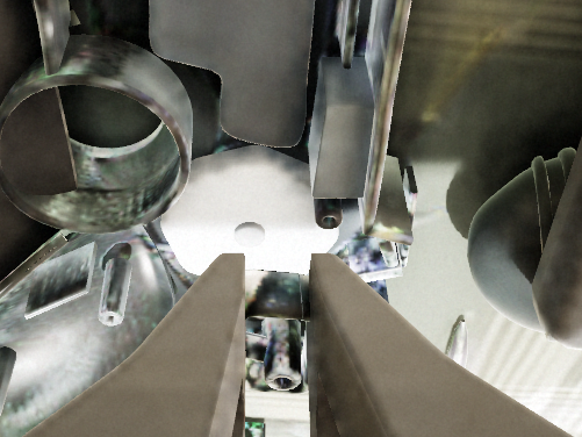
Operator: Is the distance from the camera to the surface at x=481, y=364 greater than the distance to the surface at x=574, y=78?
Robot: yes
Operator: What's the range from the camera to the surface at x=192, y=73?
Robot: 117 mm
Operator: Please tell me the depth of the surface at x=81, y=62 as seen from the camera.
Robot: 106 mm
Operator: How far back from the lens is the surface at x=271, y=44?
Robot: 106 mm
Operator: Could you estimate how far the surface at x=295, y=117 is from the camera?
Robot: 116 mm
